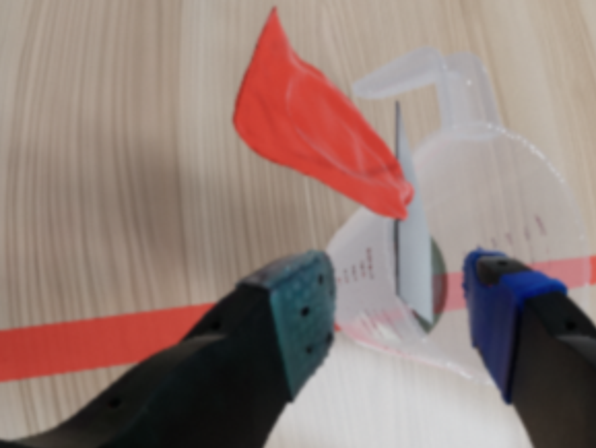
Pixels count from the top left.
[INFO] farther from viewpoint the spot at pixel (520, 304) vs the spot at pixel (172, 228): the spot at pixel (172, 228)
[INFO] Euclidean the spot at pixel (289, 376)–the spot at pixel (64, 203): 14.4 centimetres
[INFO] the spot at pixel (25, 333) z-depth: 18.3 centimetres
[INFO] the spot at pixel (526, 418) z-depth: 8.5 centimetres
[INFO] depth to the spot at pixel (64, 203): 19.9 centimetres
